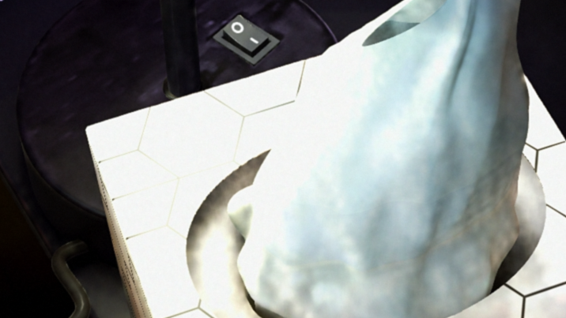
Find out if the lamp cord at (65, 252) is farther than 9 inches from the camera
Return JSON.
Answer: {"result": true}
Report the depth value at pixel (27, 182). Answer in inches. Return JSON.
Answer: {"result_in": 19.9}
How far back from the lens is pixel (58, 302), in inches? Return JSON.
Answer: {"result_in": 48.7}
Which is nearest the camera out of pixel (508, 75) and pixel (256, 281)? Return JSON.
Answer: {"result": "pixel (508, 75)"}
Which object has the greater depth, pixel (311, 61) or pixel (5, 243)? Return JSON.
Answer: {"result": "pixel (5, 243)"}
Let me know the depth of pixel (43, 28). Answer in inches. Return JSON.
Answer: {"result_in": 21.7}
